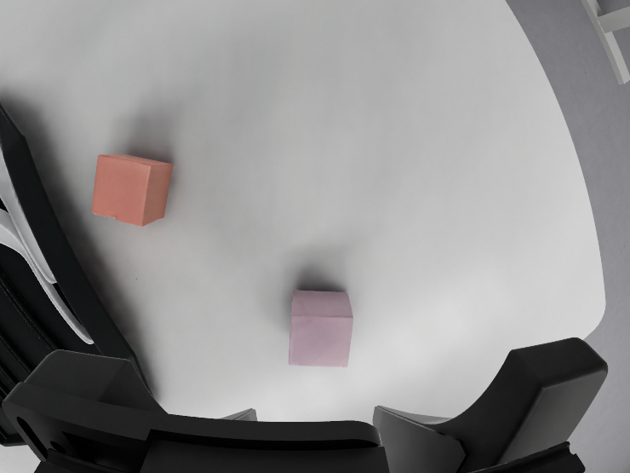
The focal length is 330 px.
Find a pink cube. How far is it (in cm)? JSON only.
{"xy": [319, 310], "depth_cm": 17.8}
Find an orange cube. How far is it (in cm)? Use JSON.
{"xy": [130, 190], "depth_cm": 15.5}
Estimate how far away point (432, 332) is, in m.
0.214
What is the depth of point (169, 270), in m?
0.201
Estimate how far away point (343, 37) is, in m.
0.163
